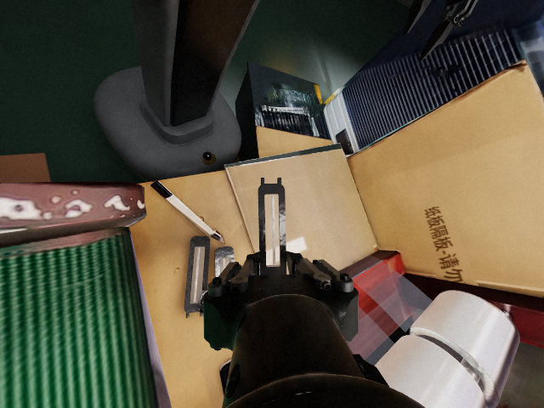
Operator: How far back from the lens is the white cylinder located at column 476, row 323 in centimeters?
Robot: Around 26.9 cm
Operator: How far back from the lens is point column 222, row 150 in centimeters?
Robot: Around 87.9 cm
Operator: How far back from the lens is point column 528, row 198 in centimeters?
Robot: Around 27.8 cm
Operator: How far back from the lens is point column 472, row 129 in centimeters?
Robot: Around 30.1 cm
Operator: How far back from the lens is the dark grey box located at column 291, row 95 in centimeters?
Robot: Around 105.9 cm
